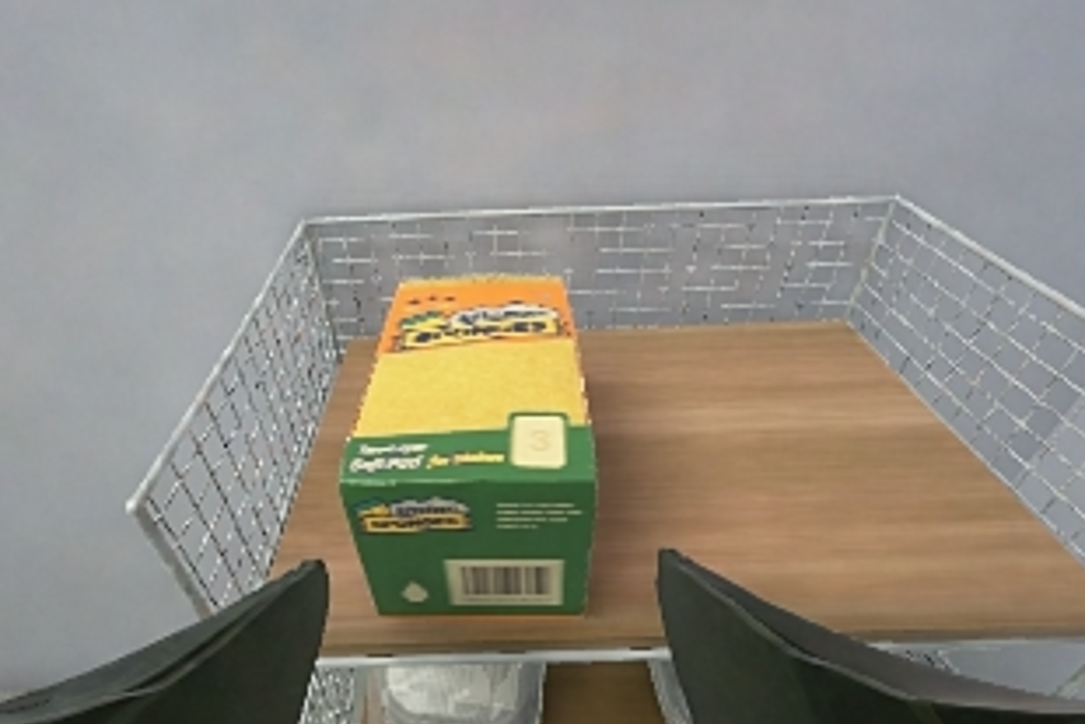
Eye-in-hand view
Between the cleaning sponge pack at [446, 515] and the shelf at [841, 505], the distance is 6 inches.
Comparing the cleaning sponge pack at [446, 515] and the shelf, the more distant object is the shelf.
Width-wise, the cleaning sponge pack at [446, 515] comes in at 3 inches.
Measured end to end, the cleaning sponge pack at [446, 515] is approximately 5 inches.
